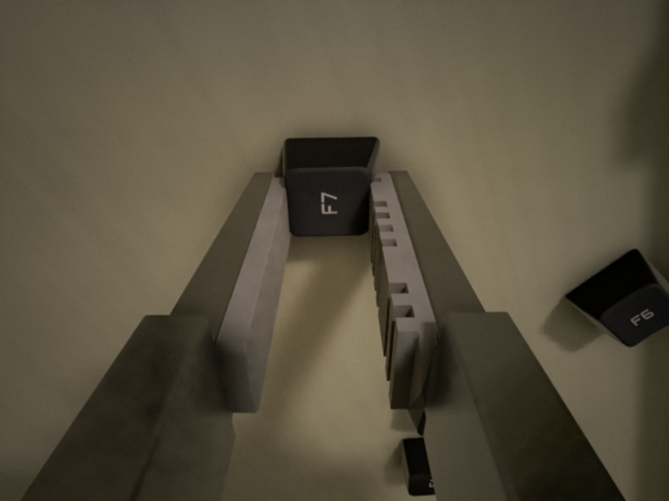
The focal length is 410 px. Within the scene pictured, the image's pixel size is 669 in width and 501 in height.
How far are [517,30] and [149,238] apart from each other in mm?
82

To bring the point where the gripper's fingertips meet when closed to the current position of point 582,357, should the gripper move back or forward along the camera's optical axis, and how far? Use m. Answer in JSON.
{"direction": "forward", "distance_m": 0.030}

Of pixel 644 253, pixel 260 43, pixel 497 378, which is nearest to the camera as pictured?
pixel 497 378

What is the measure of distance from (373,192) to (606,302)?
0.199 ft

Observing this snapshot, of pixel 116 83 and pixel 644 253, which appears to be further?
pixel 644 253

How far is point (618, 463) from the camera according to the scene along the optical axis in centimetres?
13.7

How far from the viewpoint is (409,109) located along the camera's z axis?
0.075m

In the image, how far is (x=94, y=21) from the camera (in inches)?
2.63

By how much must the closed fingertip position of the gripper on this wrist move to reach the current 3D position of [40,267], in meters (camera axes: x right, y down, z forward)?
(-0.066, 0.013, 0.013)

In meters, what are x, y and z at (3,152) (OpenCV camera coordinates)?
(-0.064, -0.019, 0.078)

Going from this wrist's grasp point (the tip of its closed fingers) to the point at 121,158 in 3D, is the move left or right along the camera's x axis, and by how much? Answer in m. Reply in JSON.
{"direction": "left", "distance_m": 0.041}

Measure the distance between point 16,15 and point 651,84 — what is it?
0.357 ft

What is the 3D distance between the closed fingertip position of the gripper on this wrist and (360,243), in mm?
15

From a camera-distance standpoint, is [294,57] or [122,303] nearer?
[294,57]

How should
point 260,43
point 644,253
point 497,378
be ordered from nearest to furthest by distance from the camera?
point 497,378 → point 260,43 → point 644,253

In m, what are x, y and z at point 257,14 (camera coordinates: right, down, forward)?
(-0.013, -0.039, 0.066)

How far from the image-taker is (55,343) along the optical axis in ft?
0.345

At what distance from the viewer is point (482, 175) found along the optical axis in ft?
0.268

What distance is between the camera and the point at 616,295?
0.289 ft

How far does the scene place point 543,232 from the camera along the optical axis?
3.50 inches

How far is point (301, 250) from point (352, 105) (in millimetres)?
33

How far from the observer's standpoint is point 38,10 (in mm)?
66

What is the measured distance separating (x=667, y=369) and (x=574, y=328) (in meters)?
0.034

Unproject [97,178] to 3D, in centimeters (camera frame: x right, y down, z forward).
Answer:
(-4.7, -1.4, 8.1)

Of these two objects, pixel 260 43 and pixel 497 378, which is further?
pixel 260 43

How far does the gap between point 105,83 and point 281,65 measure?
1.24 inches

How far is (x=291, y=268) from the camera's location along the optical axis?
0.093 metres
